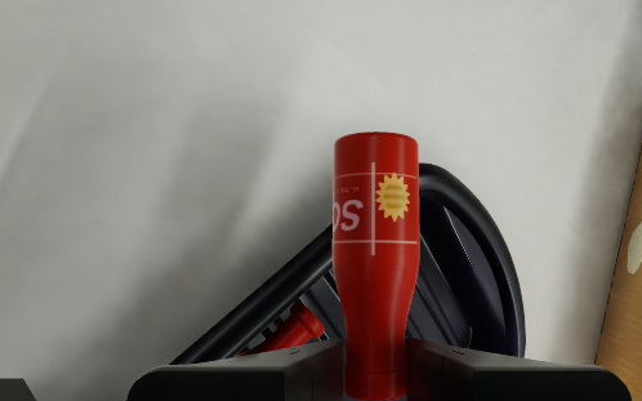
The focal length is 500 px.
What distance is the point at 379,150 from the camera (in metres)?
0.15

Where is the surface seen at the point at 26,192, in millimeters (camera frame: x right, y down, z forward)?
(-93, -3, 168)

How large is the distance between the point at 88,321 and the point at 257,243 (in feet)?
0.21

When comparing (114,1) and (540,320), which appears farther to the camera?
(540,320)

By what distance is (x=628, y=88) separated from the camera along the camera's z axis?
0.32 m

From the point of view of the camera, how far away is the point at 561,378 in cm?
8.8

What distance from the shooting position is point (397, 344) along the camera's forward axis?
0.500 feet

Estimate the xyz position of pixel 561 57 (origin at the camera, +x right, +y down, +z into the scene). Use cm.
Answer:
(14.5, -8.6, 28.3)

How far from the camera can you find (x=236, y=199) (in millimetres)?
202

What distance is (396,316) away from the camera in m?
0.15

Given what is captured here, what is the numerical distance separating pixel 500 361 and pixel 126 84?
0.15 meters

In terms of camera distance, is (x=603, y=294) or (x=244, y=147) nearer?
(x=244, y=147)

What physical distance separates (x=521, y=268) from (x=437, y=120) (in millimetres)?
118

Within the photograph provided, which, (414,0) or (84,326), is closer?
(84,326)

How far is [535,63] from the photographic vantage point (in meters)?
0.27

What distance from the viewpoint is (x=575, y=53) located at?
0.29 metres

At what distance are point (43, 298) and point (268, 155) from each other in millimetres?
91
